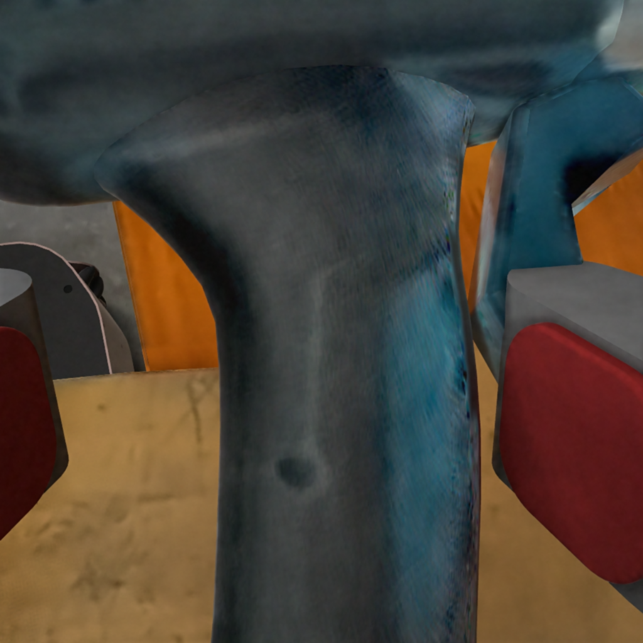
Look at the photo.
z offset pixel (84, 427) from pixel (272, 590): 124 millimetres
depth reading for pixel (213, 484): 216 millimetres
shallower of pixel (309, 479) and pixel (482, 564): pixel (309, 479)
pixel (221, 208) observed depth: 110 millimetres
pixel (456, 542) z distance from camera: 100 millimetres
